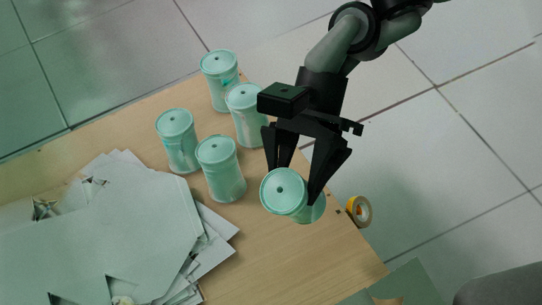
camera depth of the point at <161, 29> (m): 2.2
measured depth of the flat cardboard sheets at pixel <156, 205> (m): 1.4
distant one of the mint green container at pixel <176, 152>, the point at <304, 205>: mint green container at pixel <176, 152>
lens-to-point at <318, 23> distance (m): 2.1
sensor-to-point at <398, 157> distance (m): 1.8
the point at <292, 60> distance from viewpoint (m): 2.0
